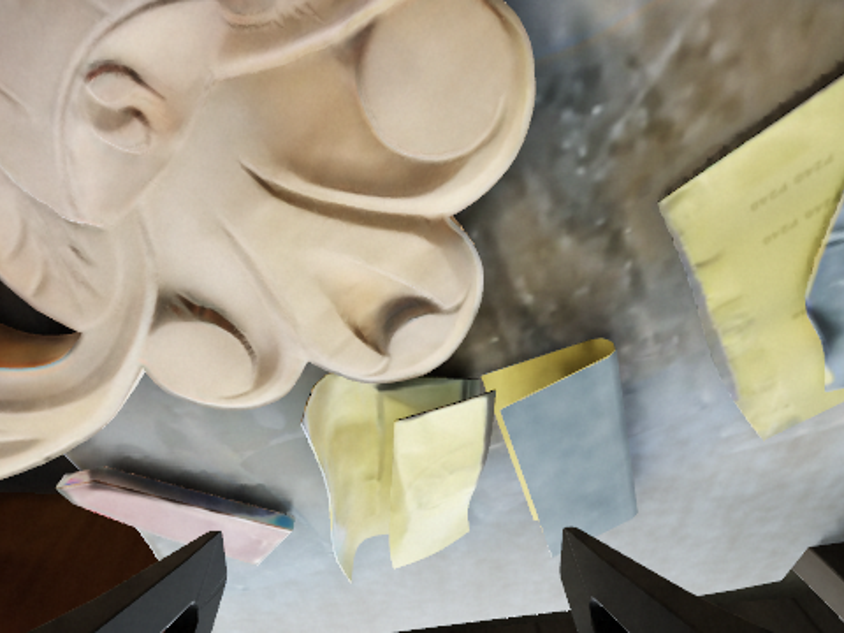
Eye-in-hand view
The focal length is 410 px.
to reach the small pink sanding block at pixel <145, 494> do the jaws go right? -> nope
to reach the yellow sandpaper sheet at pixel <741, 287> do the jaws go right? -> yep
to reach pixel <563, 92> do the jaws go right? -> yep
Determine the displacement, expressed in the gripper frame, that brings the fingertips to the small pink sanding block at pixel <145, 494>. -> left by 4.4 in; down by 1.7 in; forward by 3.1 in
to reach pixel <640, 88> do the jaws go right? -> yep
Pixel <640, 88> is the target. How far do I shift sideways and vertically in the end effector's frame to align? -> right by 2.8 in; up by 4.5 in
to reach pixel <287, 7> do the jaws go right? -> nope
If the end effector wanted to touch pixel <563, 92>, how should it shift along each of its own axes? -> right by 1.9 in; up by 4.5 in; forward by 1.7 in
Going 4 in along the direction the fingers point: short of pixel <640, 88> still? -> nope
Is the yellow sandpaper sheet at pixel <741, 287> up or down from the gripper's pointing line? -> up
